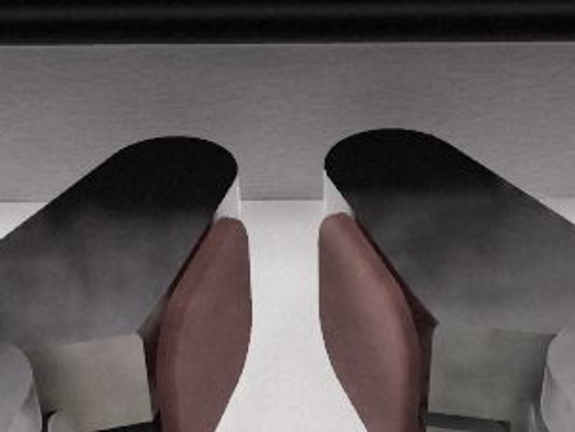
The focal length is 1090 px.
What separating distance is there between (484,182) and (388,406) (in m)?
0.04

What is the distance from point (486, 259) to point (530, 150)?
0.08m

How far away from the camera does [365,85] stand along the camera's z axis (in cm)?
17.9

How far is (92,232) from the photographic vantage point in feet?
0.49

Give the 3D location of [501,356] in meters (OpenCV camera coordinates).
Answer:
(0.026, 0.017, 0.135)

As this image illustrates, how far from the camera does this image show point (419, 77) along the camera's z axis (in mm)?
176

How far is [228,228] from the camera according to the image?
0.15 m

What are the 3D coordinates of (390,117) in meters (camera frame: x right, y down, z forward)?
(0.018, -0.018, 0.195)

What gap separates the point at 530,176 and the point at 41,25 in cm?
11.9

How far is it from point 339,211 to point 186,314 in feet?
0.10

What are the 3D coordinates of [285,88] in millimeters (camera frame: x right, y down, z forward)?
(0, -21, 180)

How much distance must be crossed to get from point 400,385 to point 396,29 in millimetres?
52

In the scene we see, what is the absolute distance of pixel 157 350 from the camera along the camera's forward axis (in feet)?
0.46

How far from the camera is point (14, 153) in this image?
21.3 cm

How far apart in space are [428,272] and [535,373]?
0.02 metres

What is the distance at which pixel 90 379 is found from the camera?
0.14 metres

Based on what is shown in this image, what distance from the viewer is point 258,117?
194mm

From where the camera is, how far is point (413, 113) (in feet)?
0.64
